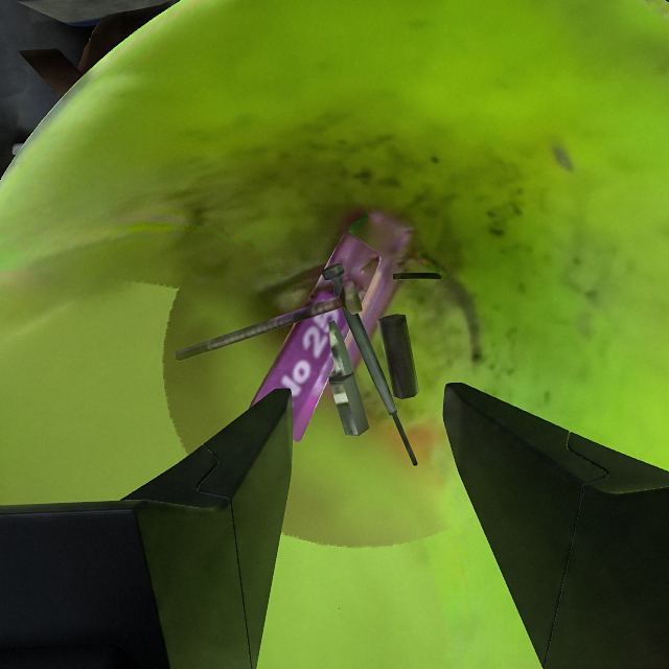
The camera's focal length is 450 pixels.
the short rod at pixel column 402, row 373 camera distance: 14.9cm
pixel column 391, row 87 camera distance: 10.4cm
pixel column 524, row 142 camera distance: 11.1cm
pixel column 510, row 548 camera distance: 8.1cm
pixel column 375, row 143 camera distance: 12.2cm
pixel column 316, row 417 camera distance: 16.2cm
